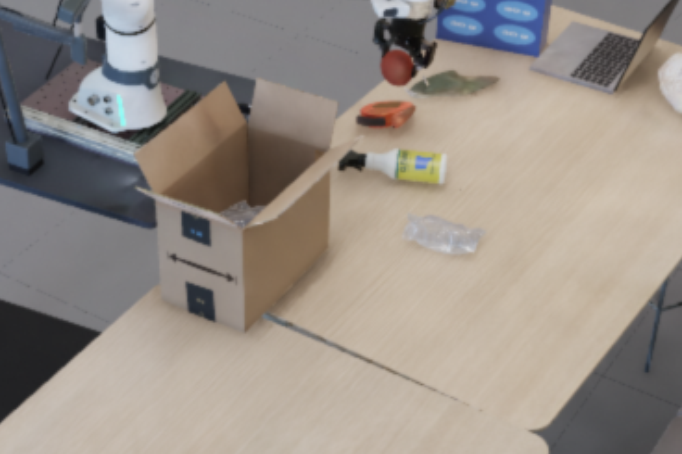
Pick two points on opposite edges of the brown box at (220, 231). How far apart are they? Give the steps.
Real span ≈ 51.7 cm
Endpoints: (195, 314), (268, 81)
Apparent span = sqrt((268 - 195)^2 + (314 - 81)^2) = 244 px
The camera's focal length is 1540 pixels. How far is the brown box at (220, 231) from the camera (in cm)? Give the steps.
Depth = focal length * real span / apparent span = 1540 * 51.7 / 244 = 326.3 cm
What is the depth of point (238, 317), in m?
3.134
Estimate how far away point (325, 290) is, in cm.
326.3
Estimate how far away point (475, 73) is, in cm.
396.2
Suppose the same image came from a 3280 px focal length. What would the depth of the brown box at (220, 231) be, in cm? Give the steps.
Depth = focal length * real span / apparent span = 3280 * 51.7 / 244 = 695.0 cm
